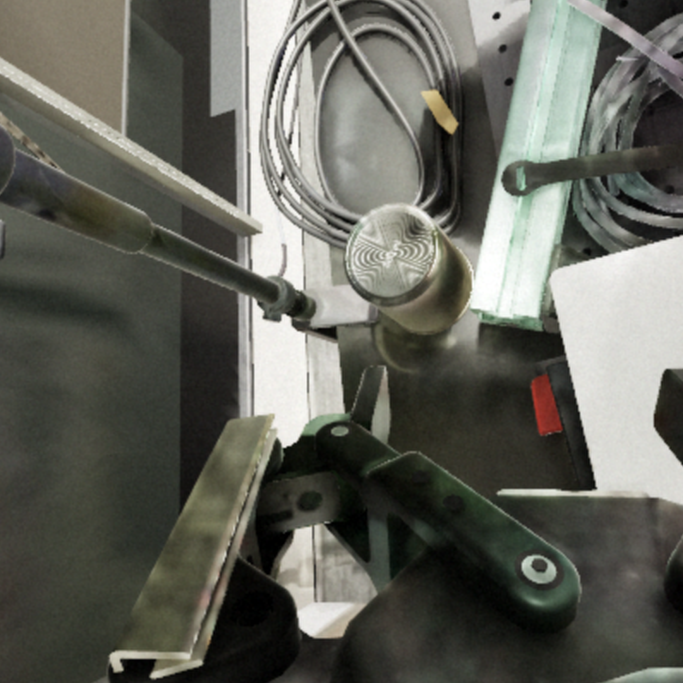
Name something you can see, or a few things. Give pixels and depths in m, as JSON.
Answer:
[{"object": "metal container", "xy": [376, 265], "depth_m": 0.278}, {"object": "dark flat bar", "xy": [632, 160], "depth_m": 0.238}]

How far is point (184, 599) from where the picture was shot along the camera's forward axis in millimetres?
70

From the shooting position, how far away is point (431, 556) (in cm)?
7.9

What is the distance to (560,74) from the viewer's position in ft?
0.868

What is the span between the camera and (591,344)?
0.225 meters

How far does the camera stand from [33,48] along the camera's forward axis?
3.424 ft

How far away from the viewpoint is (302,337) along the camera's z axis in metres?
1.438

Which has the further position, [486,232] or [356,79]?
[356,79]

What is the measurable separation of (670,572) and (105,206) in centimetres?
22.5

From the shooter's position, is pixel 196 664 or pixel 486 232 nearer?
pixel 196 664

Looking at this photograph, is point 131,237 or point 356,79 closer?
point 131,237

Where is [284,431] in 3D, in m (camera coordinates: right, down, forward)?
(-0.141, 0.258, 1.414)

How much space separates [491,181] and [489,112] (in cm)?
4.4

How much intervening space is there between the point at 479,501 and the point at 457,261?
224 mm

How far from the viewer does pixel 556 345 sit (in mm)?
286

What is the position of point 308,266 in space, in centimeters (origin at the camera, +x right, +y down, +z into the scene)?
(-7.6, -21.1, 147.5)

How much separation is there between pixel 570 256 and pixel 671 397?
0.468 feet

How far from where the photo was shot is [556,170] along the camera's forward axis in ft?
0.831
